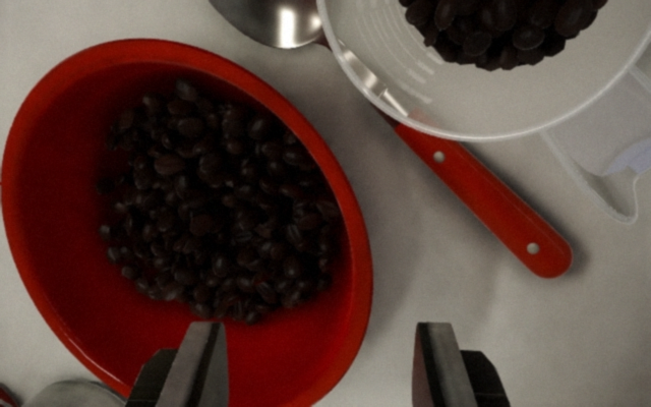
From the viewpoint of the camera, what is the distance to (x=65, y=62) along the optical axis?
229 mm

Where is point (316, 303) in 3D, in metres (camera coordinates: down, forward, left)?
(0.044, 0.279, 0.004)

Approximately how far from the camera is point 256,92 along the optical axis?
208mm

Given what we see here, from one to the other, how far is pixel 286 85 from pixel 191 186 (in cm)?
5.9

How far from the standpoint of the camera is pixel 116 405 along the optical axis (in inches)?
14.06

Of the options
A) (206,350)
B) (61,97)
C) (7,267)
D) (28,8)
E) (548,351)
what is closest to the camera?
(206,350)

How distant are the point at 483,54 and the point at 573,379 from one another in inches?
5.72

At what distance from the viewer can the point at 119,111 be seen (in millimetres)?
271

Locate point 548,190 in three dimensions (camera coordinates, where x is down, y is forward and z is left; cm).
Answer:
(-0.5, 24.4, -8.7)

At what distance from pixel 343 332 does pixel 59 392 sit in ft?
0.682

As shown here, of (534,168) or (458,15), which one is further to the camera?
(534,168)

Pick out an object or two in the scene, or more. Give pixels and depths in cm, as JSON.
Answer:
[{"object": "spoon", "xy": [432, 150], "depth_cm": 24.1}, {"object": "coffee bean", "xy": [568, 25], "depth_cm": 19.0}]

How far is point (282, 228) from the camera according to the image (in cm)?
27.2

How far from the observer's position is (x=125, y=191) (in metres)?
0.299

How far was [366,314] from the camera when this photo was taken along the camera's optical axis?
0.223 meters

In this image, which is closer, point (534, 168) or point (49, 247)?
point (534, 168)

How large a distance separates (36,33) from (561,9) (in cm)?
23.6

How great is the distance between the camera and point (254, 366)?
0.924 ft
